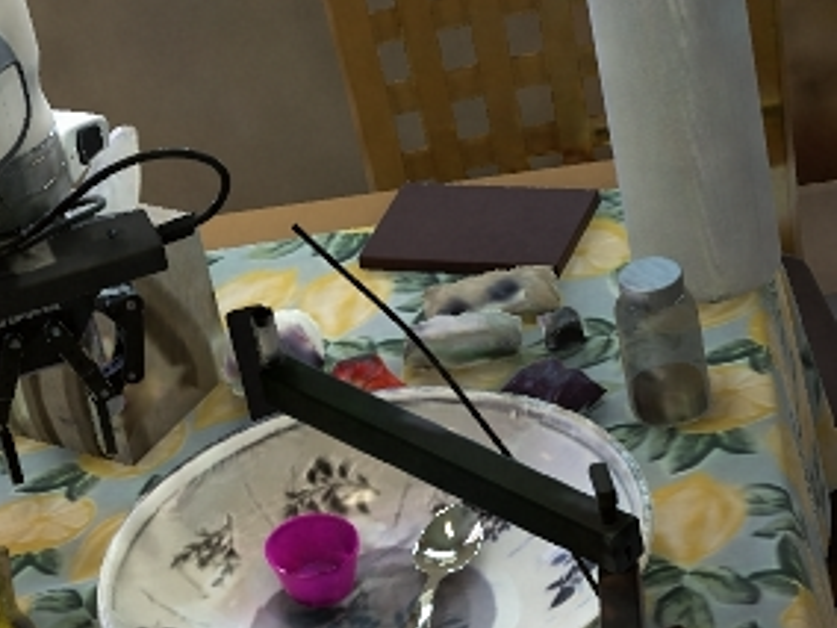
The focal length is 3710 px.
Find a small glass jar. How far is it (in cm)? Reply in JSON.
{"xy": [652, 355], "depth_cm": 236.2}
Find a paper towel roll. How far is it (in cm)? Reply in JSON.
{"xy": [643, 22], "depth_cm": 239.3}
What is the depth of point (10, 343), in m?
2.219
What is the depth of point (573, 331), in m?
2.482
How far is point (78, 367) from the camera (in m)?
2.236
